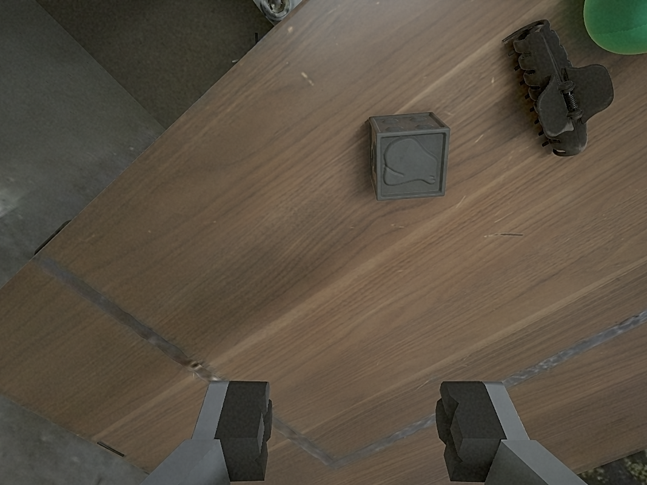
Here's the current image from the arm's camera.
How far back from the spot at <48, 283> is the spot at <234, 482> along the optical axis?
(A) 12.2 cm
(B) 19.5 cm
(B) 19.5 cm
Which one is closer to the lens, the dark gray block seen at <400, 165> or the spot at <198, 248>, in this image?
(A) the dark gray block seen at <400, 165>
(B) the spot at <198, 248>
(A) the dark gray block seen at <400, 165>
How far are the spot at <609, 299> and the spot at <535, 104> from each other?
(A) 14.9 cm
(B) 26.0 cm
(B) 26.0 cm
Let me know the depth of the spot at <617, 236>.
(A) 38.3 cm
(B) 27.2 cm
(A) 38.3 cm
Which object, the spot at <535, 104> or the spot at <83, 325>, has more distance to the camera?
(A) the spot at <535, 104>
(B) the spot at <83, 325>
(B) the spot at <83, 325>
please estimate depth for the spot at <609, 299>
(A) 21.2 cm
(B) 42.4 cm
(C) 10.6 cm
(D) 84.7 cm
(B) 42.4 cm
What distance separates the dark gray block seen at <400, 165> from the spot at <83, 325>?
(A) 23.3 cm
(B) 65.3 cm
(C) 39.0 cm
(C) 39.0 cm
